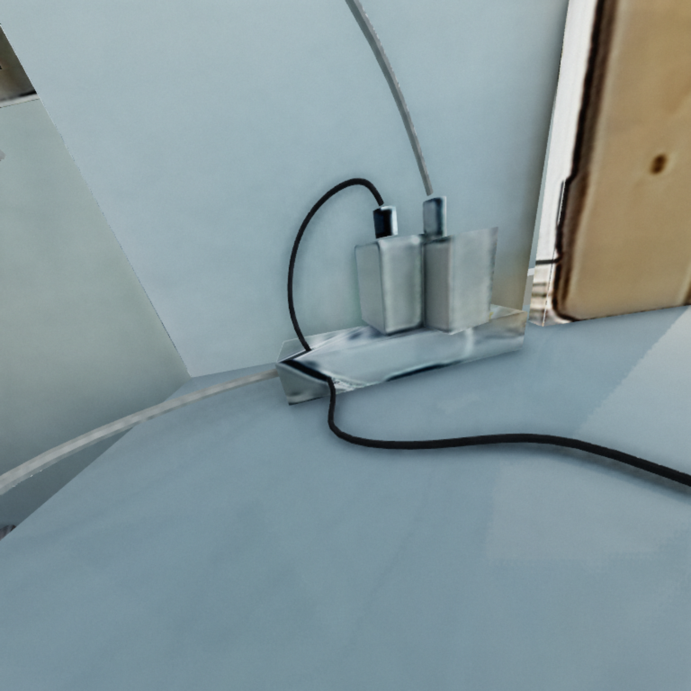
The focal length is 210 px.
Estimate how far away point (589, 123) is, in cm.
12.6
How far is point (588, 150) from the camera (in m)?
0.130
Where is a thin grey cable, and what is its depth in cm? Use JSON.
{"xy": [370, 29], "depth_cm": 7.0}
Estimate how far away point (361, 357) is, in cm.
12.6
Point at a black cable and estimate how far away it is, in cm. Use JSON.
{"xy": [678, 478], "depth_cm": 6.0}
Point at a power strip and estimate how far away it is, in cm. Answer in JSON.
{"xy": [425, 327], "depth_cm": 13.5}
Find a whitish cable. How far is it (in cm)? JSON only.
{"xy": [112, 428], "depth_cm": 10.2}
